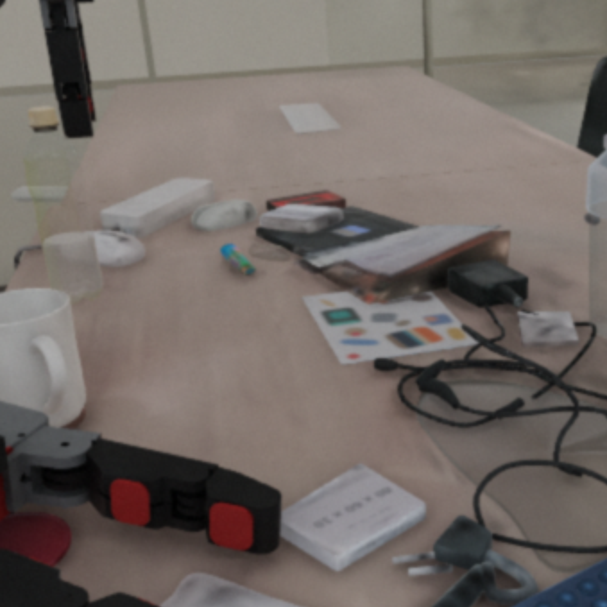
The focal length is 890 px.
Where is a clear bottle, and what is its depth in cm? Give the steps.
Location: (68, 226)
Edge pixels: (43, 125), (82, 300)
Apparent size = sqrt((82 - 43)^2 + (300 - 125)^2) = 179 px
Physical size: about 20.2 cm
Distance = focal length * physical size / apparent size = 890 * 20.2 / 179 = 100.4 cm
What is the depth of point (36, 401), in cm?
75.0
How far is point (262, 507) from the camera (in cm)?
57.7
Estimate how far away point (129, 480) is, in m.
0.592
